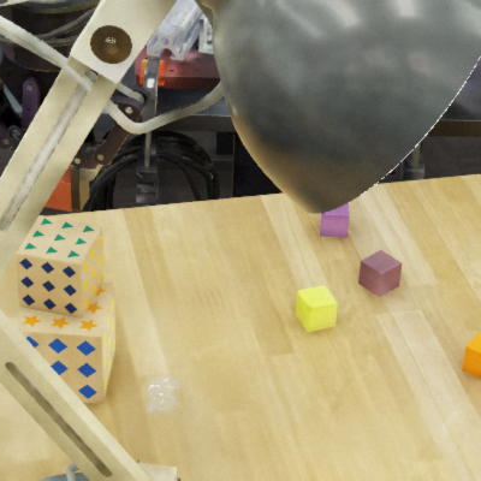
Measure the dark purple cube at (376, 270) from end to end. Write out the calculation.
True span ~ 4.2 cm
Opposite edges: (360, 260), (399, 285)
Span in pixels = sqrt((399 - 360)**2 + (285 - 260)**2) = 46 px
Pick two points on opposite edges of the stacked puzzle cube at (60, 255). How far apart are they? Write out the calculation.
True span ~ 7.4 cm
Opposite edges: (51, 312), (67, 220)
Span in pixels = sqrt((67 - 51)**2 + (312 - 220)**2) = 93 px
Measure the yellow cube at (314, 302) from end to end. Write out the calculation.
True span ~ 3.6 cm
Opposite edges: (312, 287), (320, 329)
Span in pixels = sqrt((320 - 312)**2 + (329 - 287)**2) = 43 px
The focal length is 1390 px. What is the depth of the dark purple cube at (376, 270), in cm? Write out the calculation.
Distance from the camera = focal length * true span / span in pixels = 1390 * 4.2 / 46 = 126.9 cm
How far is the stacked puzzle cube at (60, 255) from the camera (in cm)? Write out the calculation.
Distance from the camera = focal length * true span / span in pixels = 1390 * 7.4 / 93 = 110.6 cm
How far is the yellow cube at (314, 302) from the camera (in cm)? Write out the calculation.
Distance from the camera = focal length * true span / span in pixels = 1390 * 3.6 / 43 = 116.4 cm
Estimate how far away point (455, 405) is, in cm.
108.9
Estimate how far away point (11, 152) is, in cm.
282.0
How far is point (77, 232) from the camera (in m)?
1.08
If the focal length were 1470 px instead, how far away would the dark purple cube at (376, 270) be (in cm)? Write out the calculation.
Distance from the camera = focal length * true span / span in pixels = 1470 * 4.2 / 46 = 134.2 cm
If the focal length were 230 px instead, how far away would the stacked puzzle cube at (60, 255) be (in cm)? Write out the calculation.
Distance from the camera = focal length * true span / span in pixels = 230 * 7.4 / 93 = 18.3 cm
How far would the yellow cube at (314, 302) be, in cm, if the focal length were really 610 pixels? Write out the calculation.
Distance from the camera = focal length * true span / span in pixels = 610 * 3.6 / 43 = 51.1 cm
